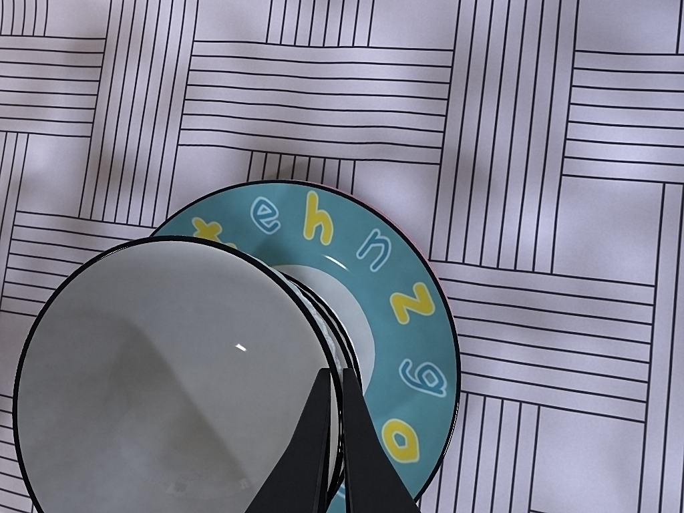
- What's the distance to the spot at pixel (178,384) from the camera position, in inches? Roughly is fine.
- approx. 7 inches
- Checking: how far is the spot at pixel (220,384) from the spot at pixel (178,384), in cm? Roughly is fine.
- approx. 2 centimetres
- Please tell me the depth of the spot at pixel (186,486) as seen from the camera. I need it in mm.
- approx. 155 millimetres
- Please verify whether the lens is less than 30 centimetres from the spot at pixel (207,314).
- yes
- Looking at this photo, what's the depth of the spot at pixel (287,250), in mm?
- approx. 224 millimetres
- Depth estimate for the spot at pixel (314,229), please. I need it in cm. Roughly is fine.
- approx. 22 centimetres
